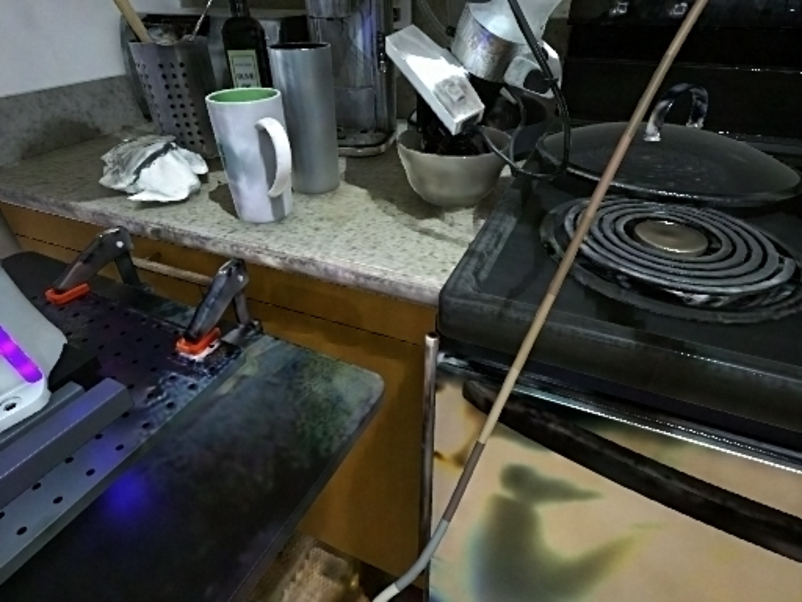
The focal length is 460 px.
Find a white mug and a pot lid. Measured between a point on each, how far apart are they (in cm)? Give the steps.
White mug: pixel (257, 182), depth ≈ 55.4 cm
Pot lid: pixel (710, 171), depth ≈ 49.0 cm
Offset across the image ≈ 50.5 cm
Depth offset = 55.4 - 49.0 = 6.4 cm
Distance = sqrt(offset across the image^2 + depth offset^2) = sqrt(50.5^2 + 6.4^2) = 50.9 cm
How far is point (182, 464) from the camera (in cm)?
37.3
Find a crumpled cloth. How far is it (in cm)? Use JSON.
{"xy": [155, 163], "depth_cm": 65.6}
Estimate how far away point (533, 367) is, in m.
0.368
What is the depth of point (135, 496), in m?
0.351
